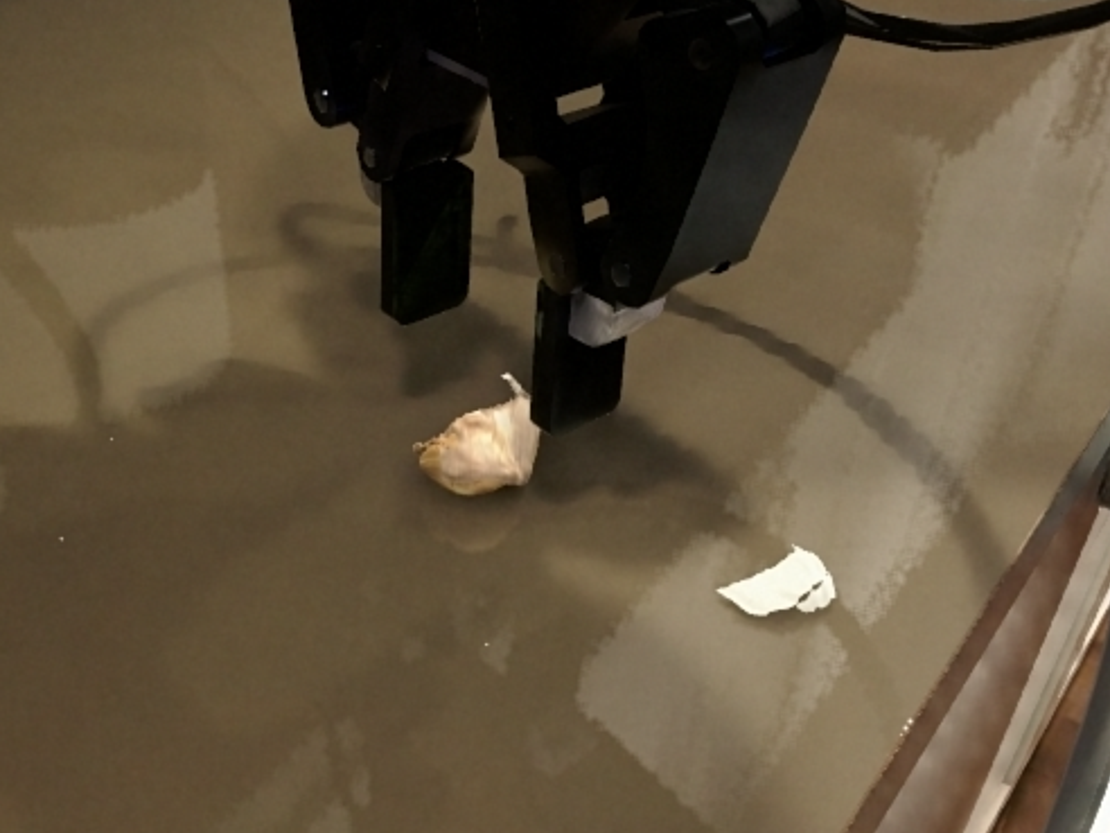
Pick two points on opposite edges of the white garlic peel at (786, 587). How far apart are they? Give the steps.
Real size ≈ 2.0 cm
Edge pixels: (749, 611), (823, 566)
Size in the image = √((823 - 749)² + (611 - 566)²) = 87 px
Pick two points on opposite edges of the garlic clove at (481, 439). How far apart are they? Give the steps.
Real size ≈ 2.2 cm
Edge pixels: (462, 415), (517, 485)
Size in the image = √((517 - 462)² + (485 - 415)²) = 89 px
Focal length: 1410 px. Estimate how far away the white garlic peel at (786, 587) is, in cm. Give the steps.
Distance = focal length × real size / size in the image = 1410 × 2.0 / 87 = 32.4 cm
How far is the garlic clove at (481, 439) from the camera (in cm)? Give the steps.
Distance = focal length × real size / size in the image = 1410 × 2.2 / 89 = 34.9 cm
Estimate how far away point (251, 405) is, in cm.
38.1
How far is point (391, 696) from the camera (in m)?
0.300
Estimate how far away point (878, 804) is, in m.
0.302
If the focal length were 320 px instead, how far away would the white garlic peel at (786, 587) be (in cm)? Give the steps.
Distance = focal length × real size / size in the image = 320 × 2.0 / 87 = 7.4 cm
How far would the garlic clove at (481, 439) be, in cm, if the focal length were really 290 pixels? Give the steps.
Distance = focal length × real size / size in the image = 290 × 2.2 / 89 = 7.2 cm
